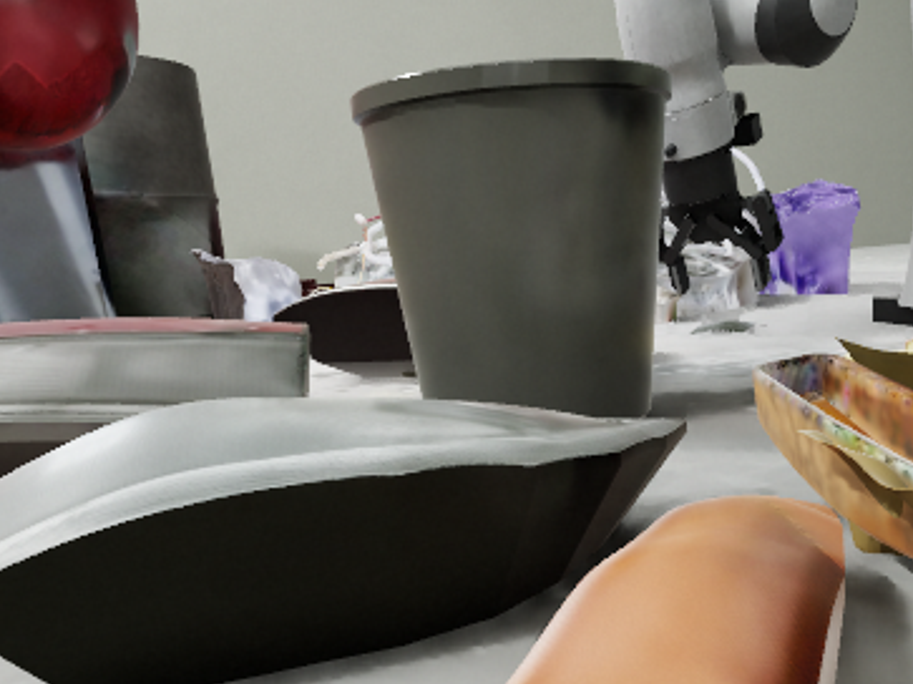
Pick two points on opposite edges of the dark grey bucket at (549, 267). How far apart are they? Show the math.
Physical size ≈ 16.9 cm
Edges: (382, 223), (658, 241)
Size in pixels = √((658 - 382)² + (241 - 223)²) = 277 px
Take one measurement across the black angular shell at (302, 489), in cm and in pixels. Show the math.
Physical size ≈ 8.3 cm
Edges: (283, 397), (339, 658)
Size in pixels = √((339 - 283)² + (658 - 397)²) = 267 px
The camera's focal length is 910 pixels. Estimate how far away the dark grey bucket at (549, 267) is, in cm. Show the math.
Distance = focal length · physical size / size in pixels = 910 · 16.9 / 277 = 55.5 cm
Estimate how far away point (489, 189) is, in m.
0.50
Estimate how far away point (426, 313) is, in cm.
55.2
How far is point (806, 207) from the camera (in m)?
1.34
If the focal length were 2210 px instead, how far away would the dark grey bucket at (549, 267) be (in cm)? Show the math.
Distance = focal length · physical size / size in pixels = 2210 · 16.9 / 277 = 134.8 cm
